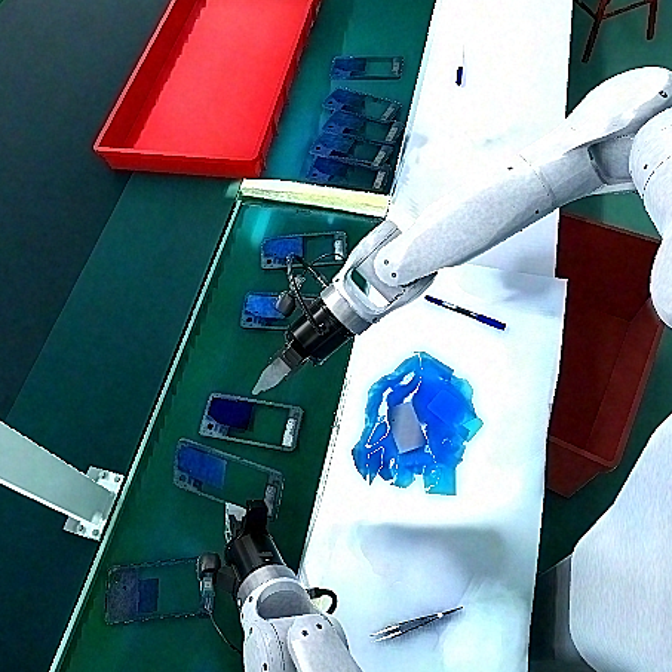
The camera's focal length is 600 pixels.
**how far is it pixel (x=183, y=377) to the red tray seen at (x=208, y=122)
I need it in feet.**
Around 2.1 ft.

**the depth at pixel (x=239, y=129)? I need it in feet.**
Looks like 4.3 ft.

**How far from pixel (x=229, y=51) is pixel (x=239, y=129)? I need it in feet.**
Best guess: 1.0 ft.

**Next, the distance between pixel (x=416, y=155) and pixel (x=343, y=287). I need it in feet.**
Around 1.9 ft, point to point.

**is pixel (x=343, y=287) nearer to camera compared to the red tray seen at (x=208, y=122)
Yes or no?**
Yes.

